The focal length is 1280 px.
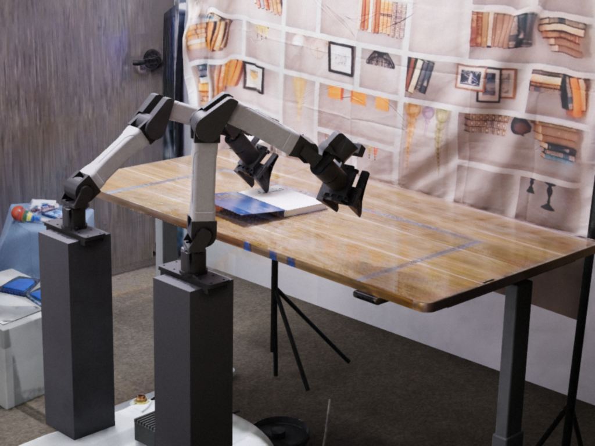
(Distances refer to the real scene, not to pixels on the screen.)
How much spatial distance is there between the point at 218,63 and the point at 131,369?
120.7 cm

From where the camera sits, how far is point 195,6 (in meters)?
4.357

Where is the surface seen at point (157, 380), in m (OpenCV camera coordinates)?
(-0.353, 0.397, 3.219)

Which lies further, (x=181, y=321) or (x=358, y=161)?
(x=358, y=161)

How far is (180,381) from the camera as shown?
3.149 m

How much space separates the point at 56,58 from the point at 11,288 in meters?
1.196

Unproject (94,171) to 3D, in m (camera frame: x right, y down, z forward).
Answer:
(-0.548, -0.140, 3.446)

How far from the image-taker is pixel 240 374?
473.9 centimetres

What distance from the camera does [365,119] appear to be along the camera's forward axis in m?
4.038

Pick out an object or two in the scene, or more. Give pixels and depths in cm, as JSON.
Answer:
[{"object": "rattle", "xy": [26, 215], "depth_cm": 486.6}, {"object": "blue book", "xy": [306, 204], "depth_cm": 372.0}]

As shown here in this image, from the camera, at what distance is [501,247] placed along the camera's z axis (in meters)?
3.431

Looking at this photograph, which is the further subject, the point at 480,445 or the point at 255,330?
the point at 255,330

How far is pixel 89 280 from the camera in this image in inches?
136.64

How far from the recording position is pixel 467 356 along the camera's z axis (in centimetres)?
491.6

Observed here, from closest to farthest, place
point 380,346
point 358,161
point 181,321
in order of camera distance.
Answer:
1. point 181,321
2. point 358,161
3. point 380,346

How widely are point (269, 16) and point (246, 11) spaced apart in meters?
0.122

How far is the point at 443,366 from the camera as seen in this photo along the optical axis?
4852mm

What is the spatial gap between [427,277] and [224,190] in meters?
0.948
